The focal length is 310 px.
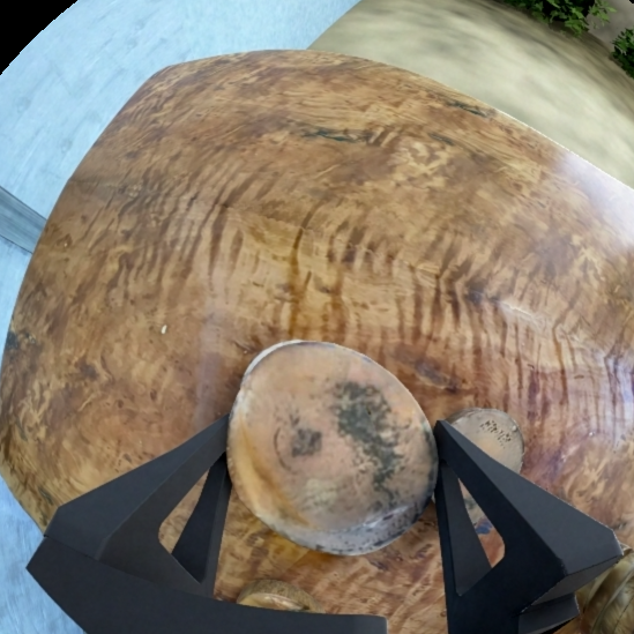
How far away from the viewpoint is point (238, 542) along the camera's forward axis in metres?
0.170

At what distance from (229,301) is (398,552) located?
20.8 cm

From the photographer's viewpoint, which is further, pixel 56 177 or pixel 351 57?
pixel 56 177

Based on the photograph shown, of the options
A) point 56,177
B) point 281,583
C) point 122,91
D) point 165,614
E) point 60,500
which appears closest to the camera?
point 165,614

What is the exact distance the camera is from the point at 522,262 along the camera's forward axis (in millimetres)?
209

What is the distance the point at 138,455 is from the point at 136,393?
0.046 meters

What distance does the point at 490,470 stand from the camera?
0.064 m

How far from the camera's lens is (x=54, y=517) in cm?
4.0

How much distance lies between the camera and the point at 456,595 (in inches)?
2.38

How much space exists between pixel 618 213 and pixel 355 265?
1.024 feet

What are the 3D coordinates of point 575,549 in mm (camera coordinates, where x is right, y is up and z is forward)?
(45, -40, 30)

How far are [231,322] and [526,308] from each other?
0.214 meters

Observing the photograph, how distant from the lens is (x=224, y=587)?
0.526 feet

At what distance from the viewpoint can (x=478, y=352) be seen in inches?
7.59

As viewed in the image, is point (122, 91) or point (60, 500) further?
point (122, 91)

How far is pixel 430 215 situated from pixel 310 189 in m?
0.094

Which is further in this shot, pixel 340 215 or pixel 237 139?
pixel 237 139

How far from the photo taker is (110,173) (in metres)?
0.267

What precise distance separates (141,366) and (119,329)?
0.128 feet

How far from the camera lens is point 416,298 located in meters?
0.206

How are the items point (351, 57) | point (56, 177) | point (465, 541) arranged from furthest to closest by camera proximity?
point (56, 177), point (351, 57), point (465, 541)

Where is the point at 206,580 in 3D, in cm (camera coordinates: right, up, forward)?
(-3.9, -8.2, 7.2)

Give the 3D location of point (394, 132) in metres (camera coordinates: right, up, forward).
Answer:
(0.064, 0.172, 0.249)
